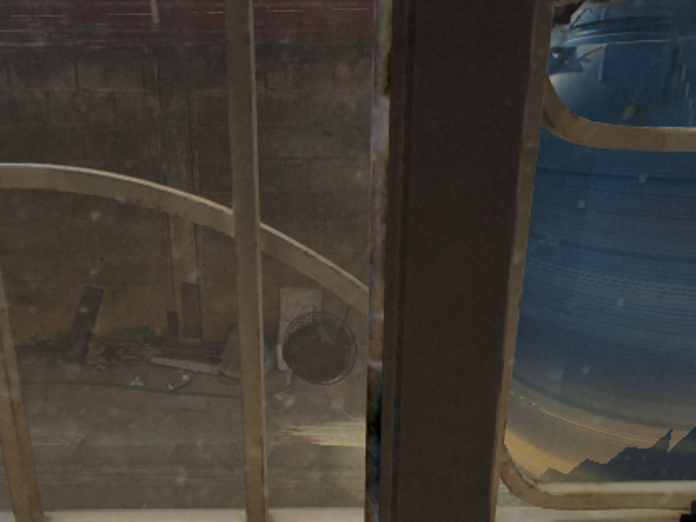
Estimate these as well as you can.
How far does the camera sit from the surface at x=393, y=224, in centimeters? No need to be exact. Answer: 14 cm
I want to know how far the surface at x=393, y=224 is from the surface at x=464, y=129. (in centimeters) No need to be exact. Answer: 3 cm
How far off is the surface at x=488, y=182 from whoever took this picture, in centimeters? No need to be exact. Answer: 14 cm
Give the 3D distance separating the surface at x=381, y=87 and the surface at x=376, y=409. (in centimeters) No need to be exact. Answer: 9 cm
The surface at x=391, y=32 is how far from the camera, in centimeters? No need to be exact. Answer: 13 cm
what depth is the surface at x=459, y=109 at
(in centimeters) No need to be exact. Answer: 13 cm
